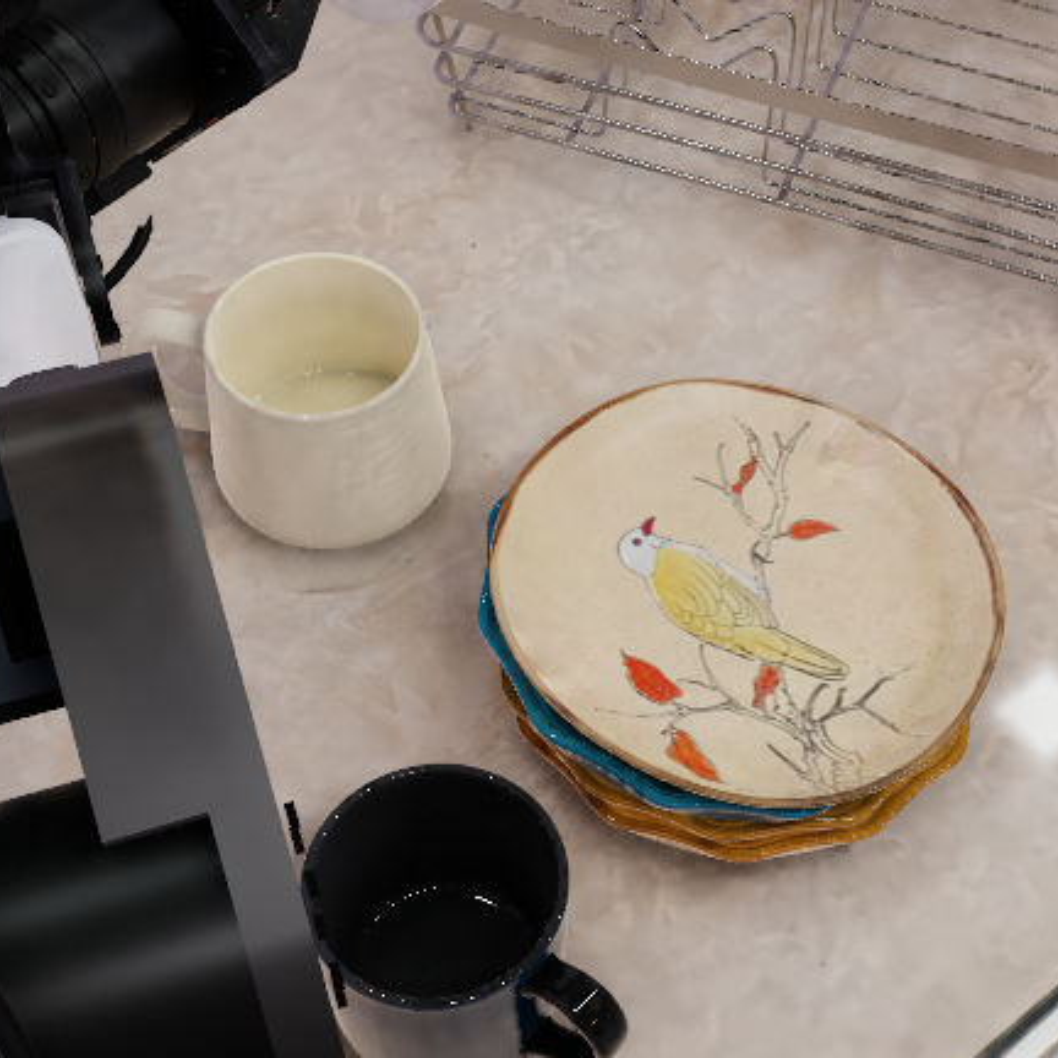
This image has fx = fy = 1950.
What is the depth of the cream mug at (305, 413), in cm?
81.2
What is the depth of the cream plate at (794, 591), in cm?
75.1
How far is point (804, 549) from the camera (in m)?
0.782
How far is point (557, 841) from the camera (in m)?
0.661
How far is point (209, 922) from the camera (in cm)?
29.3
